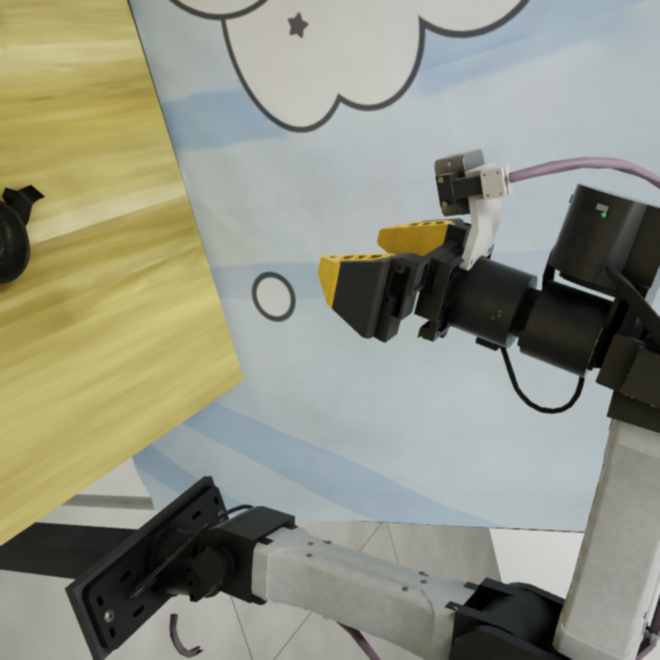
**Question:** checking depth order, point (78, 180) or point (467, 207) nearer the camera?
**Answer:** point (467, 207)

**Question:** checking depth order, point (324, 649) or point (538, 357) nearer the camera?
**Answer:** point (538, 357)

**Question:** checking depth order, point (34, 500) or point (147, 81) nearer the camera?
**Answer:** point (34, 500)

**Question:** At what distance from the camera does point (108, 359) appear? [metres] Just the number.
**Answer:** 0.754

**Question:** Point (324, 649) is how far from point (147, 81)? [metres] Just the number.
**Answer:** 1.914

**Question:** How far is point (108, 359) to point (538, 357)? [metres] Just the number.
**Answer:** 0.430

